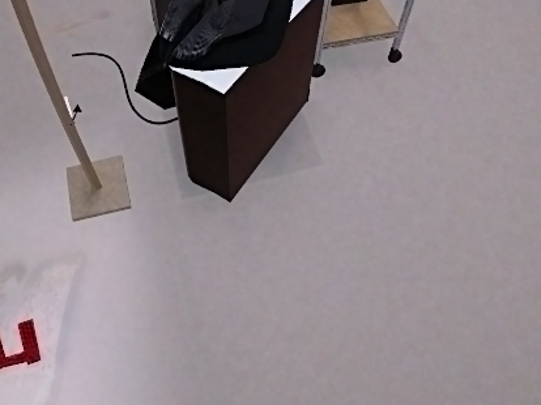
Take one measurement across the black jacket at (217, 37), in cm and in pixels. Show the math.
Real span ≈ 25.5 cm
Edges: (164, 16), (270, 58)
Span in pixels = √((270 − 164)² + (58 − 16)²) = 114 px
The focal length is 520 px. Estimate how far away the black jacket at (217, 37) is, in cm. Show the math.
Depth = focal length × real span ÷ span in pixels = 520 × 25.5 ÷ 114 = 116.3 cm
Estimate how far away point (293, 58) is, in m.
1.355
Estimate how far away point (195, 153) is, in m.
1.349
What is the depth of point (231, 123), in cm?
118.2
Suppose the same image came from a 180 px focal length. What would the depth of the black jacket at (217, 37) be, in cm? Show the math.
Depth = focal length × real span ÷ span in pixels = 180 × 25.5 ÷ 114 = 40.3 cm
